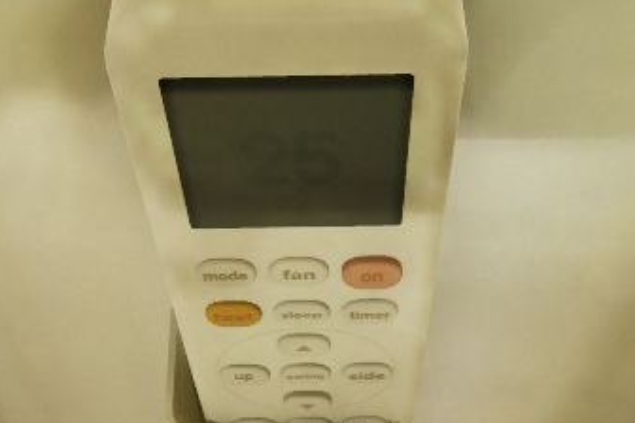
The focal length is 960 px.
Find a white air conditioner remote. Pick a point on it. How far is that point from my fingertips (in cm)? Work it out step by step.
Where the fingertips would meet: at (275, 377), depth ≈ 9.2 cm
White air conditioner remote: at (318, 223), depth ≈ 14.7 cm
Ahead = object depth - fingertip depth = 14.7 - 9.2 = 5.5 cm
Right of the fingertips ≈ 0.4 cm
Down from the fingertips ≈ -1.8 cm
Total distance = √(ahead² + right² + down²) = √(5.5² + 0.4² + (-1.8)²) = 5.8 cm
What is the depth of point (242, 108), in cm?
12.6
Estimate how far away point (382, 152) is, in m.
0.133
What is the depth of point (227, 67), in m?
0.120
